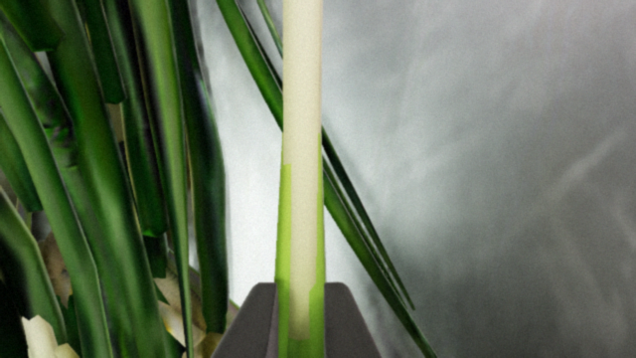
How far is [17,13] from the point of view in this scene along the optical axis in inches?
5.62

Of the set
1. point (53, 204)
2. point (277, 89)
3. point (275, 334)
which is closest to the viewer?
point (275, 334)

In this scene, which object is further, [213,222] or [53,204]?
[213,222]

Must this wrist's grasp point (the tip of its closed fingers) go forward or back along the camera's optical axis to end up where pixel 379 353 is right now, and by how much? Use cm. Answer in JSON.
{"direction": "back", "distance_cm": 2.2}

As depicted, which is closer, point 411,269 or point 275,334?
point 275,334

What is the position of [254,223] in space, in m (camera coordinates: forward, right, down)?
(0.173, -0.017, 0.012)

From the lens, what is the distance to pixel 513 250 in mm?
170

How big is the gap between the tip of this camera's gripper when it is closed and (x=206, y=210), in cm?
7.9

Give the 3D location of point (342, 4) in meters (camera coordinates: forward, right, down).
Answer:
(0.177, 0.007, -0.049)

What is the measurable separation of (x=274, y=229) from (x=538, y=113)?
0.079m

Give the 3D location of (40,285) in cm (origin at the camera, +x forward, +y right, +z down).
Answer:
(15.2, -6.7, 2.6)

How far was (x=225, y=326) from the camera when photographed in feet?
0.546

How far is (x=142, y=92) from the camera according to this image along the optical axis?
165mm

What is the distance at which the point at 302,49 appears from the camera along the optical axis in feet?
0.302

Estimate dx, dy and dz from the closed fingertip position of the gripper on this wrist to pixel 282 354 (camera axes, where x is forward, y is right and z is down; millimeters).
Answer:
(-2, -3, 6)

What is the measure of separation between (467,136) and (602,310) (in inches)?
2.31

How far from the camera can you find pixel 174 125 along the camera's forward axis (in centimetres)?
16.3

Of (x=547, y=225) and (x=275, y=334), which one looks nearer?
(x=275, y=334)

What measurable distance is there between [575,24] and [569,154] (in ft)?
0.120

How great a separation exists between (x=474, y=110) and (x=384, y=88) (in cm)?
2.6

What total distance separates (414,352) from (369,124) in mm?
63

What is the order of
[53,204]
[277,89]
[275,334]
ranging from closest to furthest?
[275,334] → [53,204] → [277,89]

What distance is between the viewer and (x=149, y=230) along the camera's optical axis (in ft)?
0.520

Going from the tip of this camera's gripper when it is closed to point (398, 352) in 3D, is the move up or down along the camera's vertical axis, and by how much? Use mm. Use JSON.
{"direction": "down", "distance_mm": 27}

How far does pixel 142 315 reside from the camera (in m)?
0.161

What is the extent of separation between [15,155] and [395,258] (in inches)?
3.81

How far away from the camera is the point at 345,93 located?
0.175m
